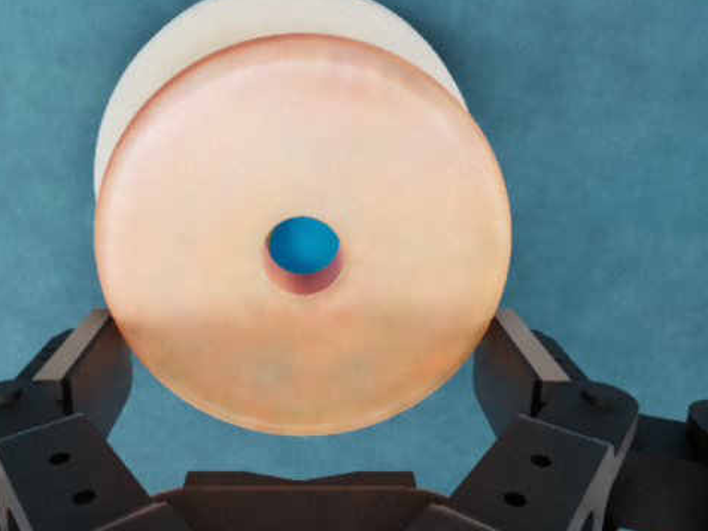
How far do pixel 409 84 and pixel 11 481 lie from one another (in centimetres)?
9.2

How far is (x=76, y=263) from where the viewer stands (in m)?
0.206

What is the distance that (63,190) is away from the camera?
19.8 centimetres

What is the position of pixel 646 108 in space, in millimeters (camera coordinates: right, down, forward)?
(91, -50, 205)

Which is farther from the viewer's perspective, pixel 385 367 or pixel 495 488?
pixel 385 367

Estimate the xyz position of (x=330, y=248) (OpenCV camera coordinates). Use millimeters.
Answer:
(-6, -4, 148)

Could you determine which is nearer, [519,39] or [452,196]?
[452,196]

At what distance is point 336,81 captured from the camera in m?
0.120

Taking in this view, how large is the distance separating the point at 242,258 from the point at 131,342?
0.031 metres

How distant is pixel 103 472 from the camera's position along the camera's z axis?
0.245ft

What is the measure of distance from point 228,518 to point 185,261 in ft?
0.207

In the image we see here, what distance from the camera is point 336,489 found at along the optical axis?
0.084 meters

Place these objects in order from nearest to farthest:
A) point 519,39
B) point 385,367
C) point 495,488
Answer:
point 495,488, point 385,367, point 519,39

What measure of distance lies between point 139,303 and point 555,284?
0.475 feet

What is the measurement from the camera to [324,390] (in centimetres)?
14.0

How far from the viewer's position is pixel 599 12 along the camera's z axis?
195mm

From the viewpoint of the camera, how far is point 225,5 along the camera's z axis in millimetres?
155

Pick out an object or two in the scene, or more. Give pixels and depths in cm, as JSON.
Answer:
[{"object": "orange ring toy", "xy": [222, 182], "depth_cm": 12.4}]
